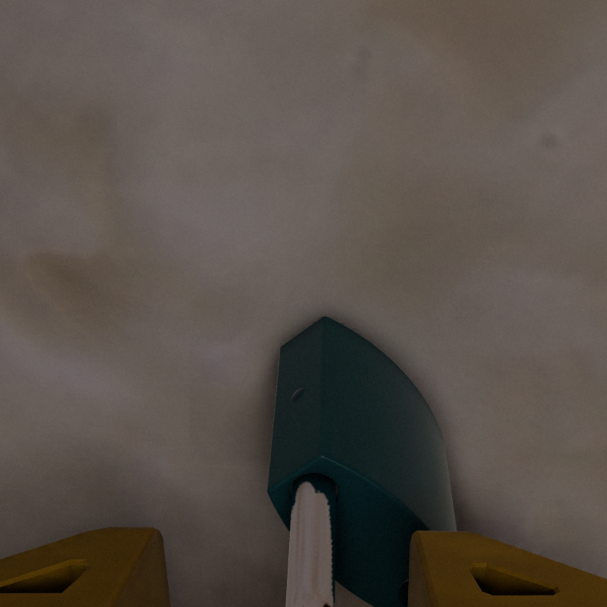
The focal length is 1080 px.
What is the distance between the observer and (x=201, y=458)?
0.433ft

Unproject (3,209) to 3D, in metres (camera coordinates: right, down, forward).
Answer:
(-0.032, -0.010, 0.116)

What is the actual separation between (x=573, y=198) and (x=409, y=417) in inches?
1.15

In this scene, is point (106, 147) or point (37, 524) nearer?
point (106, 147)

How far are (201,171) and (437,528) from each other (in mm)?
44

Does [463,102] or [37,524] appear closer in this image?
[463,102]

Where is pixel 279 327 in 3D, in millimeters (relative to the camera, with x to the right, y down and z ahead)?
(-3, 3, 122)

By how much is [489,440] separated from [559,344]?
1.5 cm

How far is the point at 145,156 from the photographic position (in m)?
0.112

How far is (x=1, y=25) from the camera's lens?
10.6 cm

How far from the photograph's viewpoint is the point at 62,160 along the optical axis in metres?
0.113

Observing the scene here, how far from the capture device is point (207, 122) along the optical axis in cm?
11.0

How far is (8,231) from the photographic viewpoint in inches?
4.62

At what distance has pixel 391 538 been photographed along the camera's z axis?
4.07 inches

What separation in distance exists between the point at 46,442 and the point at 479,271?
0.056 m

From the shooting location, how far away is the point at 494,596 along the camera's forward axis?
2.89 inches

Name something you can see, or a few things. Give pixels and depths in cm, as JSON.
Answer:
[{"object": "padlock", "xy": [354, 442], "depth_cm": 10.3}]
